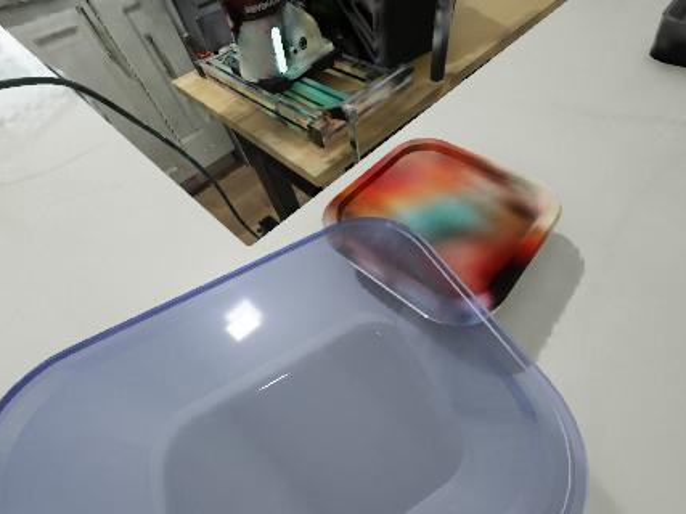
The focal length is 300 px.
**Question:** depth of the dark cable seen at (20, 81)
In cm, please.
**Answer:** Depth: 36.6 centimeters.

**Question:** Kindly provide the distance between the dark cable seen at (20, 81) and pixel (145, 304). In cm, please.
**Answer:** Close to 38.1 centimeters.

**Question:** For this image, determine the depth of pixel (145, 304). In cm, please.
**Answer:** 19.4 centimeters, roughly.

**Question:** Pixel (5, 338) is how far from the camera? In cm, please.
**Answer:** Depth: 19.4 centimeters.

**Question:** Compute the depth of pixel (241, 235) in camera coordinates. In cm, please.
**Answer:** Estimated at 146.6 centimeters.

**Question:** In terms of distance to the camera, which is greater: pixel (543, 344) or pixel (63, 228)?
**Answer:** Pixel (63, 228) lies farther out.

